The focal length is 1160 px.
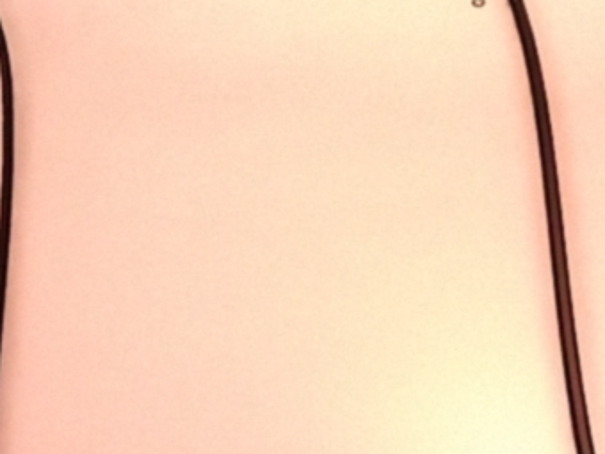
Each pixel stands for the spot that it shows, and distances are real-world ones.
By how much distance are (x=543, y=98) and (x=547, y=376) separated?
0.338 ft

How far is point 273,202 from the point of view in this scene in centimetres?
39.0

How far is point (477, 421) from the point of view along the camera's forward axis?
331mm

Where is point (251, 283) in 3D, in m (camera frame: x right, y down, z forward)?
(-0.016, 0.018, 0.372)

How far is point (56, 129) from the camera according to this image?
0.425 metres

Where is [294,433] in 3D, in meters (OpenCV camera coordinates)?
(-0.002, 0.061, 0.338)

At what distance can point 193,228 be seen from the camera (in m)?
0.389

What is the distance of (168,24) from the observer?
0.447 m

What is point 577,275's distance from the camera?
1.162 ft

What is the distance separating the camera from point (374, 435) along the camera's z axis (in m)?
0.334

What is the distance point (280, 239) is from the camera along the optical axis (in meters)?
0.380

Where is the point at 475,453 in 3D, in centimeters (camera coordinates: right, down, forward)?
(5.0, 6.5, 32.5)

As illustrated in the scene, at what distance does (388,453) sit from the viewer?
33.0 centimetres
